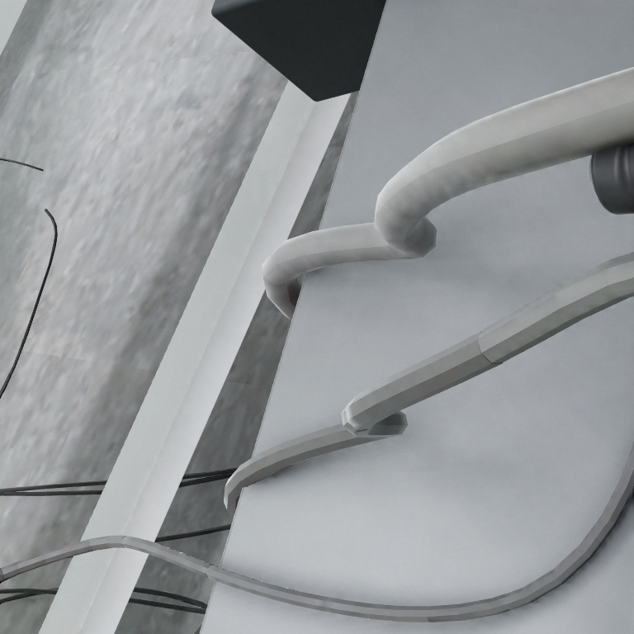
At what distance from the camera does the surface at (622, 327) appear (cm)? No need to be exact. Just the number. Answer: 32
the depth at the surface at (302, 366) (cm)? No need to be exact. Just the number. Answer: 39
Depth ordering question: the surface at (41, 286) in front of the surface at (466, 538) relative to the camera? Answer: no
Please tell me the depth of the surface at (323, 348) as seen from the camera. [cm] No need to be exact. Just the number. Answer: 38
Can you tell how far the surface at (32, 617) is from the camera (cm)? No need to be exact. Just the number. Answer: 173
Calculate the distance from the surface at (41, 286) to the surface at (622, 327). [cm] No need to be exact. Just the number. Answer: 179
